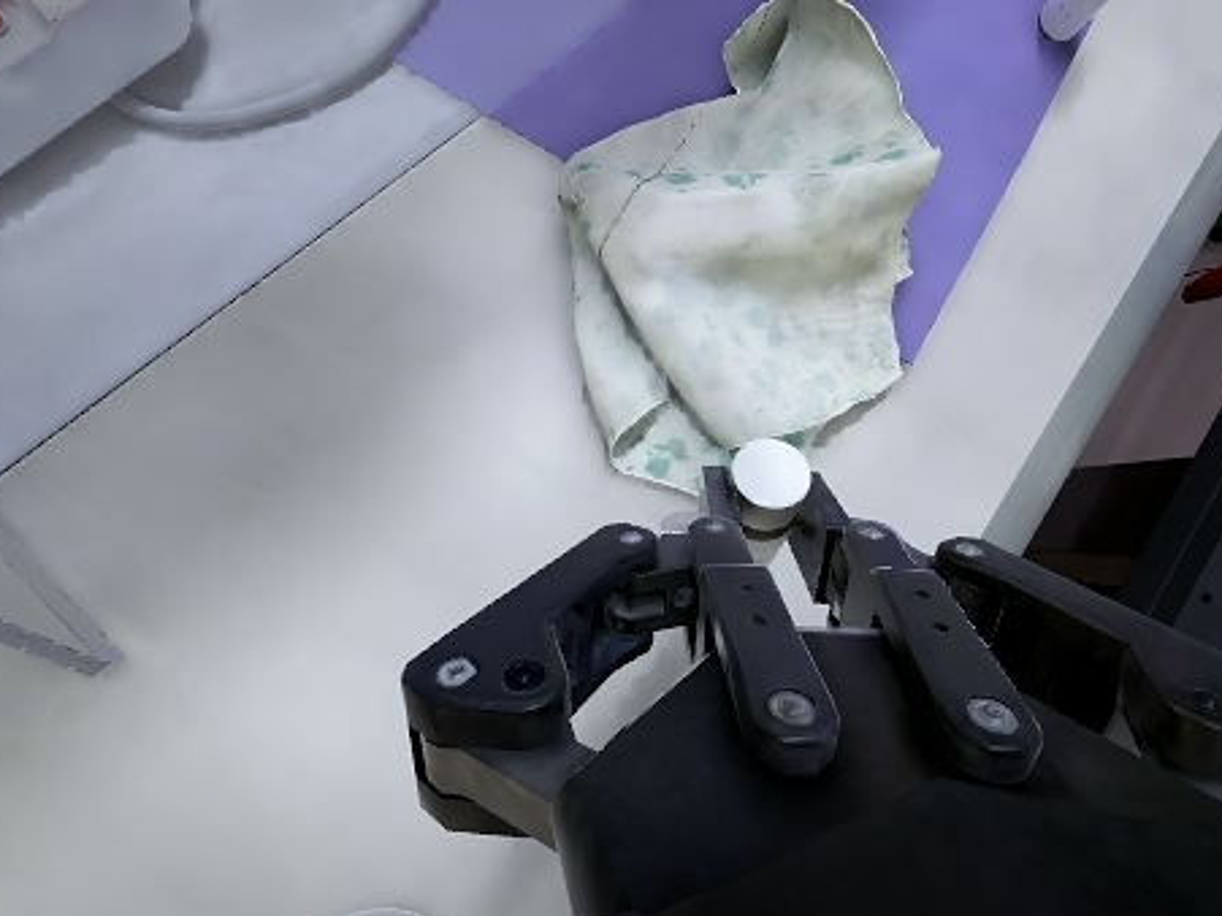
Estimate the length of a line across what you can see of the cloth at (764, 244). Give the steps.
Actual span ≈ 20.7 cm
Edge pixels: (586, 384), (916, 125)
Span in pixels = √((916 − 586)² + (384 − 125)²) = 420 px
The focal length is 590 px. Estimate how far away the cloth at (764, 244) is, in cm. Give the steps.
Depth = focal length × actual span ÷ span in pixels = 590 × 20.7 ÷ 420 = 29.1 cm
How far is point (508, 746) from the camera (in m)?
0.080
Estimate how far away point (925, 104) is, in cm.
33.3
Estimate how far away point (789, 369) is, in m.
0.303
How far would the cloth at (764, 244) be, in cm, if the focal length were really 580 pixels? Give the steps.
Depth = focal length × actual span ÷ span in pixels = 580 × 20.7 ÷ 420 = 28.6 cm
